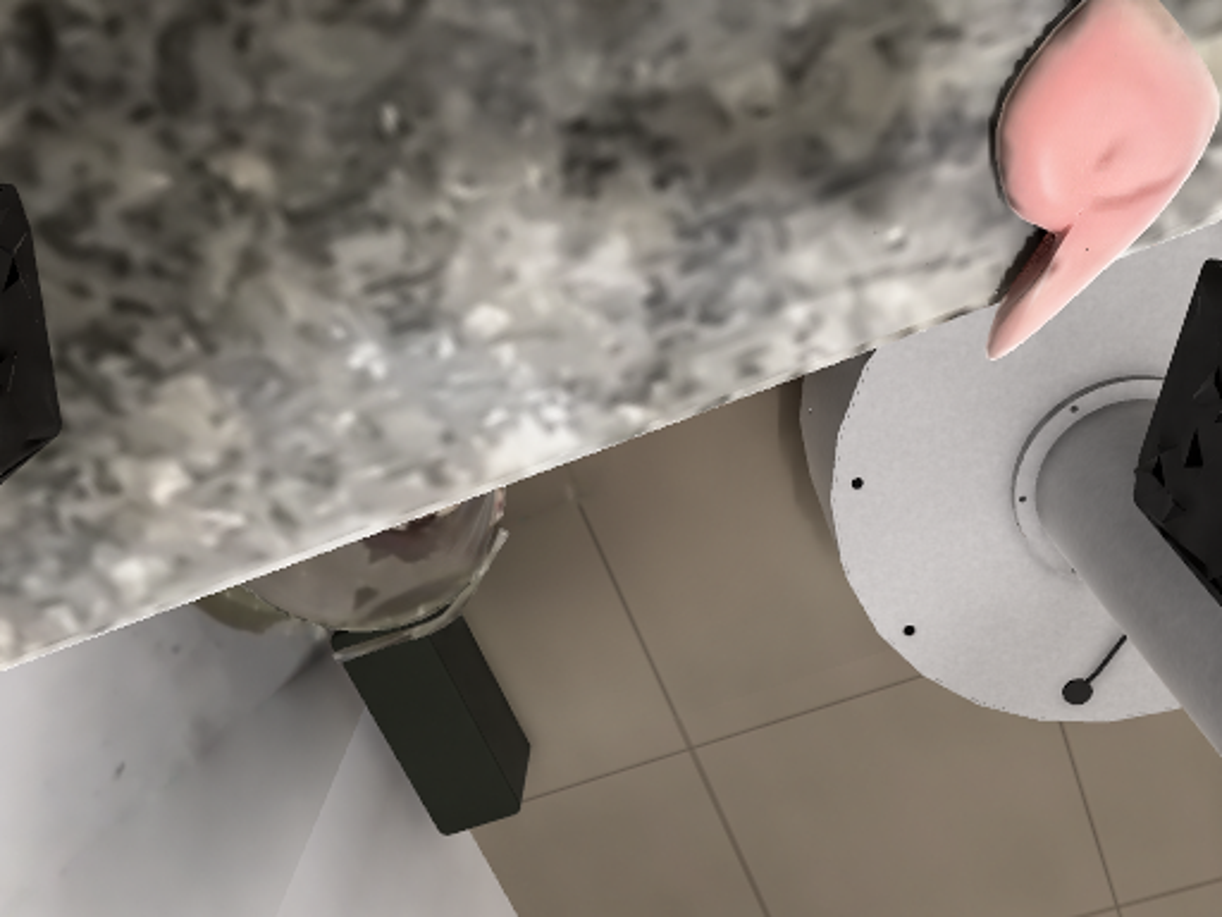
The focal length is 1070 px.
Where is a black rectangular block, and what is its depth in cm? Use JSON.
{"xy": [404, 686], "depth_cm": 122.6}
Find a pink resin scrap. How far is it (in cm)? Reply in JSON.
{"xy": [1118, 75], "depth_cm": 13.8}
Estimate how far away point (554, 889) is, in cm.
148.8
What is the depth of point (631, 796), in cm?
142.4
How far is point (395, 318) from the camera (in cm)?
16.0
